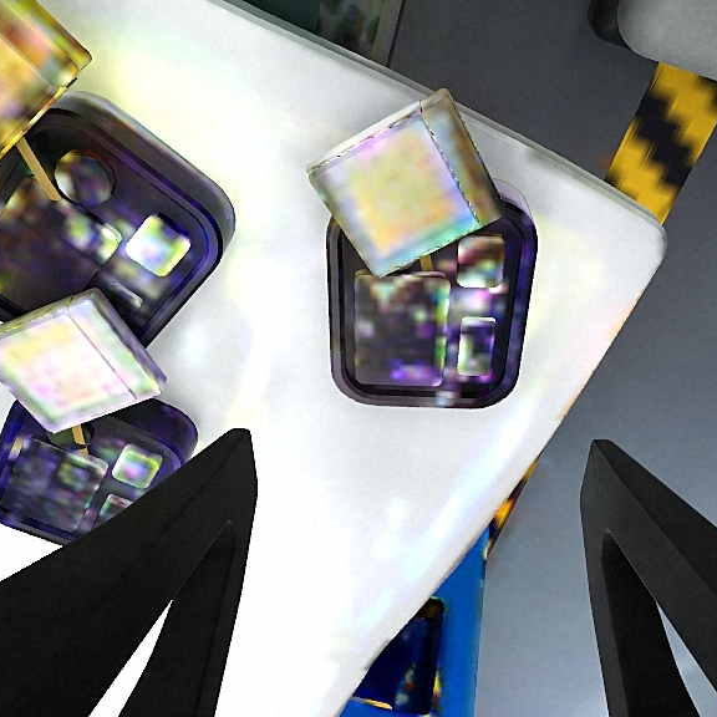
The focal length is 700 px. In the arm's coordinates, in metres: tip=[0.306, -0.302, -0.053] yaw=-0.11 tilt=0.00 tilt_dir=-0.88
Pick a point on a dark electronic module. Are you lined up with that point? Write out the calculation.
Dark electronic module: pixel (430, 269)
Going straight down, the gripper lands at: (422, 342)
Offset right in the image ≈ 0.001 m
Offset up in the image ≈ 0.015 m
Image right, in the arm's axes = (cos(yaw), sin(yaw)) = (cos(-0.11), sin(-0.11)) = (0.994, -0.110)
Image up, in the arm's axes = (-sin(yaw), cos(yaw)) = (0.110, 0.994)
Move = offset right × image right + offset up × image up = 0.001 × (0.994, -0.110) + 0.015 × (0.110, 0.994) = (0.003, 0.015) m
Goal = tip + move = (0.306, -0.302) + (0.003, 0.015) = (0.309, -0.287) m
Length of the move = √(0.003² + 0.015²) = 0.015 m
Lined up (within 0.02 m)? 0.015 < 0.02, so yes
